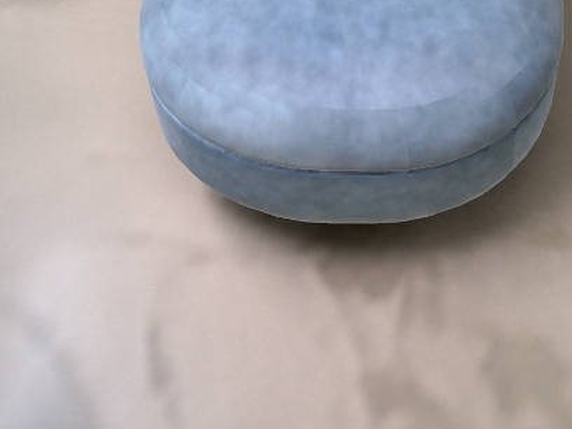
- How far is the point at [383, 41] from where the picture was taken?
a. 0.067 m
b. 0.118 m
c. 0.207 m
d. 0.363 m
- b
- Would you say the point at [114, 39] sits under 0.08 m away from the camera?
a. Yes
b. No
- b
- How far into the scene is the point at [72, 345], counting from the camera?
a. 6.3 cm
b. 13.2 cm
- b
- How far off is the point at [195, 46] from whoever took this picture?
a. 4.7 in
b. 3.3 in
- a
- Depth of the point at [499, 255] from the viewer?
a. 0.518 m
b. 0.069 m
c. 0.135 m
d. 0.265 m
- c
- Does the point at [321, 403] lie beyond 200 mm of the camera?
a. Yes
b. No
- b
